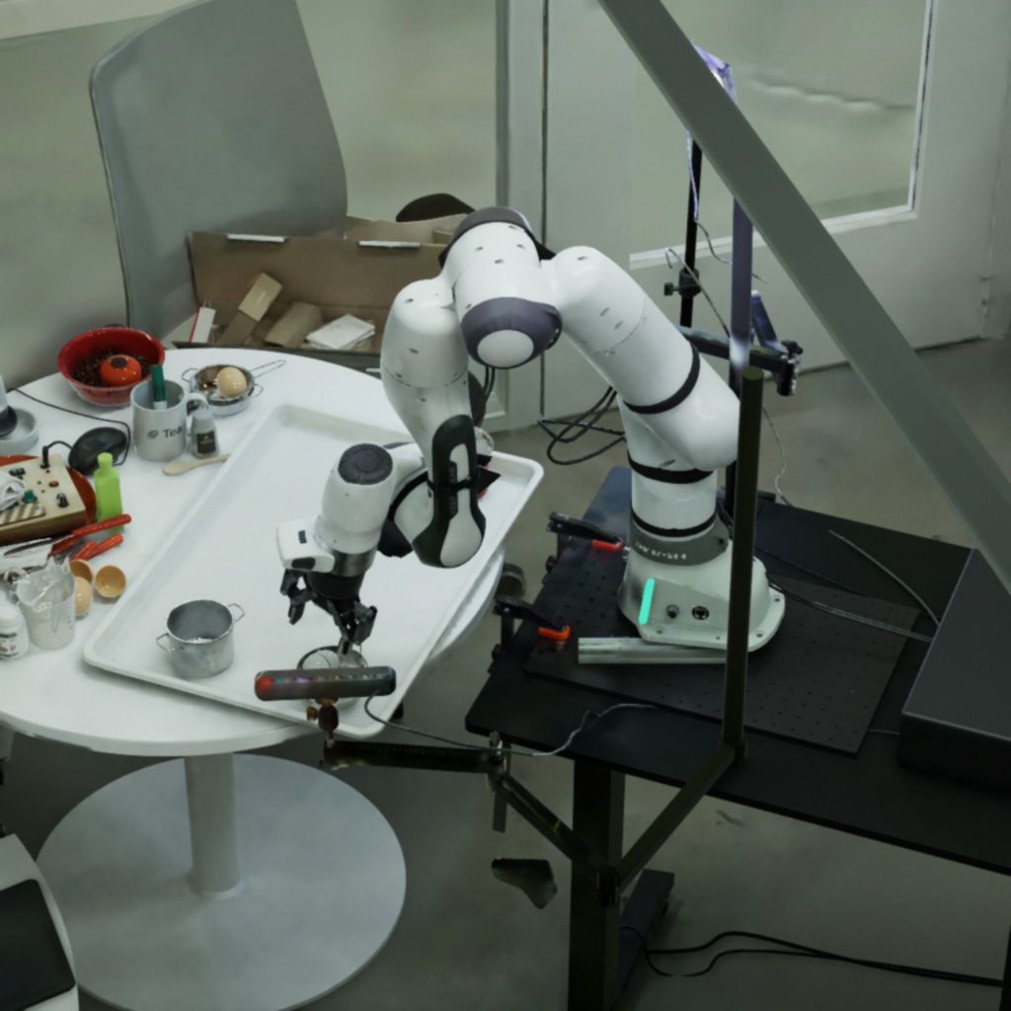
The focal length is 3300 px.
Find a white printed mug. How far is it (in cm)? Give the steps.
Position in the image: (154, 427)
Edge pixels: (170, 380), (170, 461)
Apparent size = 461 − 380 = 81 px
True size ≈ 12.1 cm
Distance = focal length × true size ÷ apparent size = 3300 × 12.1 ÷ 81 = 493.0 cm
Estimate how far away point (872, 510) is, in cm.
603.4
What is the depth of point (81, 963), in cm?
513.0
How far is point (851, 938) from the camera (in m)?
5.187
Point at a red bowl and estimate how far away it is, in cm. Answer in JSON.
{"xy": [84, 349], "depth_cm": 511.8}
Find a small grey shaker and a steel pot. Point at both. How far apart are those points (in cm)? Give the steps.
Small grey shaker: pixel (204, 441), depth ≈ 493.9 cm
Steel pot: pixel (203, 637), depth ≈ 462.8 cm
Gap in the image plane ≈ 28.1 cm
Depth gap = 493.9 − 462.8 = 31.1 cm
Straight-line distance = √(gap in the image plane² + depth gap²) = √(28.1² + 31.1²) = 41.9 cm
